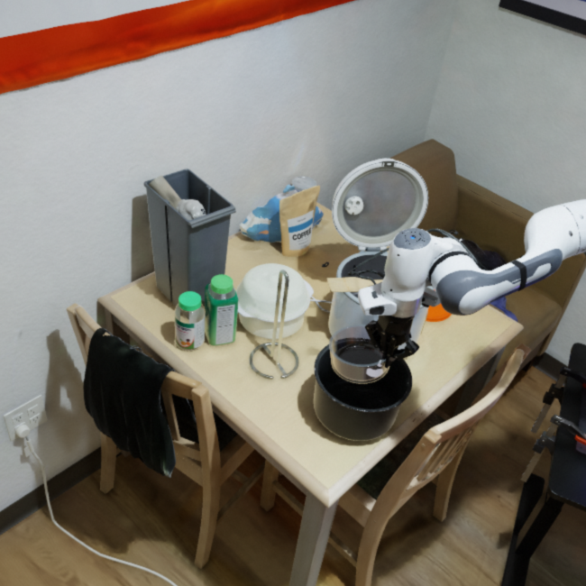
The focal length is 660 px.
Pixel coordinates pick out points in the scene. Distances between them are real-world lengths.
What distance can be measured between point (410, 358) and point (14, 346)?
1088 millimetres

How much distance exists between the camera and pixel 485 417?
8.951 ft

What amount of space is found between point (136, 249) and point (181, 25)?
0.646 m

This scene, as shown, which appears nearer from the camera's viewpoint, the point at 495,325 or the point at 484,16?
the point at 495,325

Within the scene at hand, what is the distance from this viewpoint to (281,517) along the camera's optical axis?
229.1cm

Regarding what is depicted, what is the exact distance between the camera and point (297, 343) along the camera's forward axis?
1843mm

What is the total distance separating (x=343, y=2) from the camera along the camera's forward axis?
202.5 cm

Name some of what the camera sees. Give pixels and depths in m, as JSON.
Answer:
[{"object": "black cloth", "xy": [123, 369], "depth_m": 1.595}, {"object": "wooden chair", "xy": [380, 502], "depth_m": 1.768}, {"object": "green lidded bottle", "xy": [191, 330], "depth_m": 1.721}]

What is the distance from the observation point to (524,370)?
2.960 m

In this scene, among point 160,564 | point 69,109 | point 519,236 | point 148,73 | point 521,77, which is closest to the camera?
point 69,109

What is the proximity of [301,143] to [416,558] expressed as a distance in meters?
1.464

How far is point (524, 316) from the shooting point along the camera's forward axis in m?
2.562

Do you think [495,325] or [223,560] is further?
[223,560]

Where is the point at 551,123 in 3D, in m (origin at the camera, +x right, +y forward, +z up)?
(0.973, 2.477, 0.638)

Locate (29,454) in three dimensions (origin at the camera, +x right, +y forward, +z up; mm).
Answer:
(-812, 2018, -498)

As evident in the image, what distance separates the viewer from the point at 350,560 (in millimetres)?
2032

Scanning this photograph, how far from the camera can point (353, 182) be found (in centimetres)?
172.9

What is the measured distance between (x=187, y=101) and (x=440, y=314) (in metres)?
0.962
